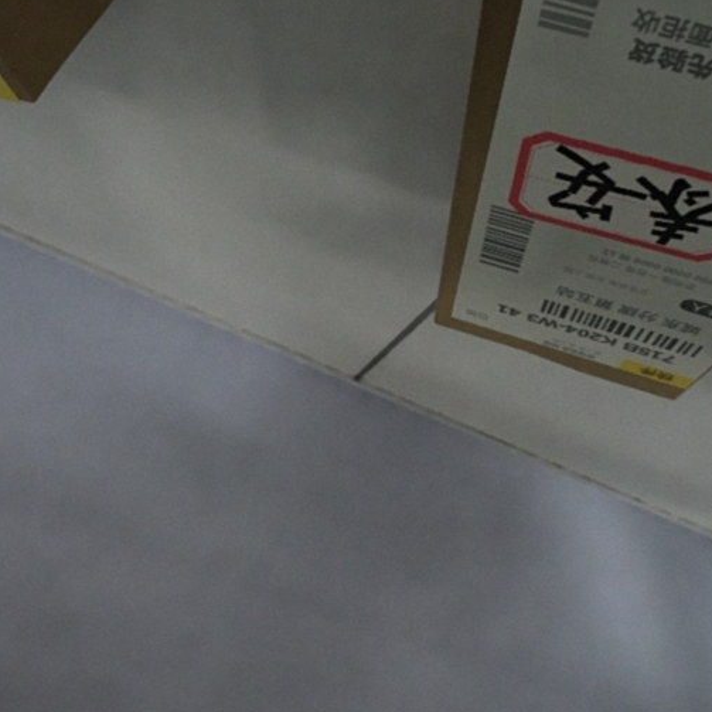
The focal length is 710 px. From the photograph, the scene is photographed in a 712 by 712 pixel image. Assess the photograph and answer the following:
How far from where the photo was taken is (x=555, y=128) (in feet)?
0.438

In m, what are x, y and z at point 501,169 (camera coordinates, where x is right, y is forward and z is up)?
(0.031, 0.150, 0.040)

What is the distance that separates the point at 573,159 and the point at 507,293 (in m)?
0.060

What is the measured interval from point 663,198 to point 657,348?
0.214 ft

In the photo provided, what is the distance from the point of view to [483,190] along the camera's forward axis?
15.8 cm

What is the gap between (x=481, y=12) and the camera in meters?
0.117

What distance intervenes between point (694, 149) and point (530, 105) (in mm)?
31

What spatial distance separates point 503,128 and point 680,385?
0.112 m

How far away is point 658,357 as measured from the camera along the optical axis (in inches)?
7.76

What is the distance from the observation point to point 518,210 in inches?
6.29

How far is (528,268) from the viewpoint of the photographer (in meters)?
0.180

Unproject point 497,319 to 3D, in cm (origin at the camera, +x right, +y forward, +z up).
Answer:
(4.3, 21.1, 1.1)

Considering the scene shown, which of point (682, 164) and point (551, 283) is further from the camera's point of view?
point (551, 283)

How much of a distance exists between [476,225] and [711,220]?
2.10 inches

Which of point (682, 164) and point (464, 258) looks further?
point (464, 258)

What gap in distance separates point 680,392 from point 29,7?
0.207 meters

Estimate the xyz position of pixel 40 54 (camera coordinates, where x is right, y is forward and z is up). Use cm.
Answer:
(-8.0, 19.0, 7.7)

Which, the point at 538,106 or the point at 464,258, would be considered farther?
the point at 464,258

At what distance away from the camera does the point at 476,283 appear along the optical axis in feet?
0.644

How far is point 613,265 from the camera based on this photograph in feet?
0.543

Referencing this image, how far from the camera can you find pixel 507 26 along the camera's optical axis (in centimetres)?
11.8
